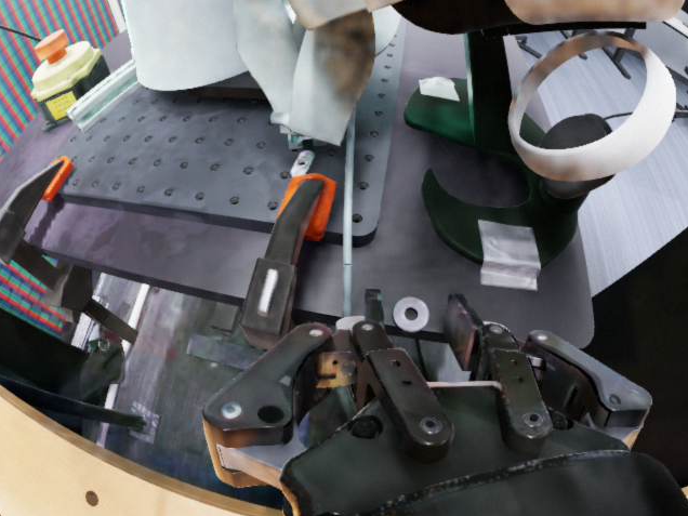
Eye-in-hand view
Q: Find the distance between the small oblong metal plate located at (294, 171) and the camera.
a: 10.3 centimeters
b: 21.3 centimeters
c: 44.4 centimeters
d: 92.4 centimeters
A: b
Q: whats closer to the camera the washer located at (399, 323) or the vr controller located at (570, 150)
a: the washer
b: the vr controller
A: b
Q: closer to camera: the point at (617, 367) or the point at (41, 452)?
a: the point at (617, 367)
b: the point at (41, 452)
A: b
